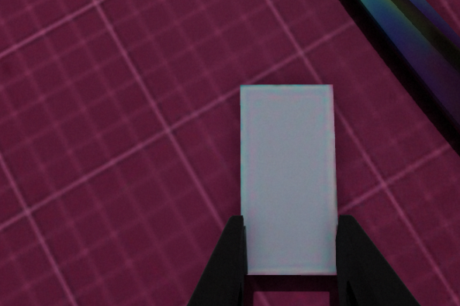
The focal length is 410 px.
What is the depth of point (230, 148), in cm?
13.0
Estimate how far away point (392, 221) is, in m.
0.13
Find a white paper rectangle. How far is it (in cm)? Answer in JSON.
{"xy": [299, 114], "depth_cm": 11.1}
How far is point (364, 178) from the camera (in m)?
0.13
